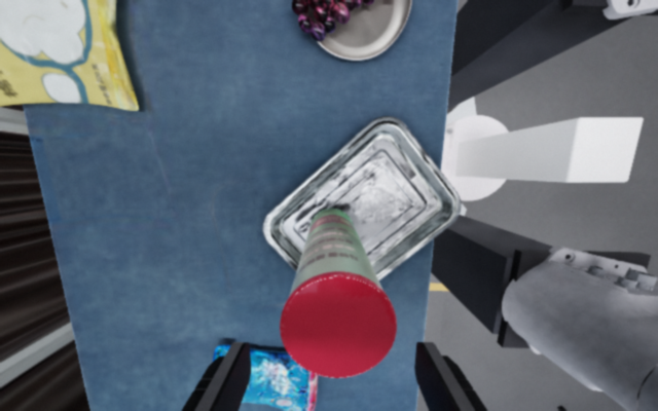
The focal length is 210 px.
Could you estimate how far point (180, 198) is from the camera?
30.8cm

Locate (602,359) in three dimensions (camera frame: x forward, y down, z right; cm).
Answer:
(22.5, 16.8, 30.0)

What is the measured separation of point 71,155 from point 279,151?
29.9 cm

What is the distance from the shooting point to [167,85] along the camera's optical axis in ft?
0.922

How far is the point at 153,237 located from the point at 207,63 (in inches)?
10.55

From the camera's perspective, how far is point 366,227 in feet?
1.036

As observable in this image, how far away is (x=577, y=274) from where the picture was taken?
0.918 feet

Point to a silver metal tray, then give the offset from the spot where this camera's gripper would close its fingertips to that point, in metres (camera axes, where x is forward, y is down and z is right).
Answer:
(393,187), offset (0.197, -0.102, 0.093)

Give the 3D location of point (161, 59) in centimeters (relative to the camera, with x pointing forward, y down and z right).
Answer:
(27.5, -19.6, -22.4)

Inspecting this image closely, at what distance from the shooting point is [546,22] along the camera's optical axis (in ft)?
1.015

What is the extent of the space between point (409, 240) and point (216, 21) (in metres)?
0.403

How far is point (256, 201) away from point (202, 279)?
0.522 ft

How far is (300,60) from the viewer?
27.7 cm

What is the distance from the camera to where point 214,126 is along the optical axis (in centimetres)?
29.1

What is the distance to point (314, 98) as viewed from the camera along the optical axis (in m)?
0.285

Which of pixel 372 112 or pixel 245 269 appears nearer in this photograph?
pixel 372 112

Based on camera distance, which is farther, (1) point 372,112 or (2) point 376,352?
(1) point 372,112

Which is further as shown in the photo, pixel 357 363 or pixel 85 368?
pixel 85 368
